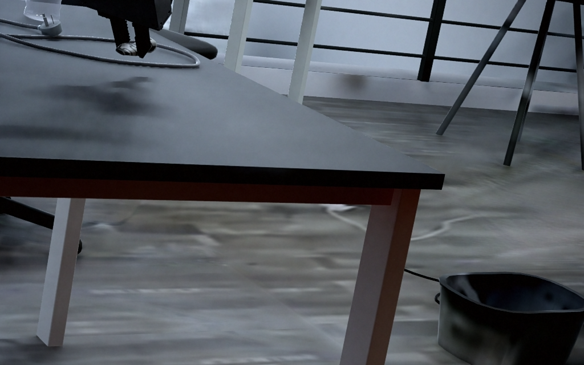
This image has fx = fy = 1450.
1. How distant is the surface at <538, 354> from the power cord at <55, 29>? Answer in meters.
1.63
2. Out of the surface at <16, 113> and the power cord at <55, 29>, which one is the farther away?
power cord at <55, 29>
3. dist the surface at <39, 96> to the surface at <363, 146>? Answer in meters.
0.50
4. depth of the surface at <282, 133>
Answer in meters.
2.22
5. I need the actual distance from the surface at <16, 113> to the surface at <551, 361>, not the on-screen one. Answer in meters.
2.06
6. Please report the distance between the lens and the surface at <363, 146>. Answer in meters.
2.24
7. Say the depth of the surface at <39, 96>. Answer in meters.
2.15
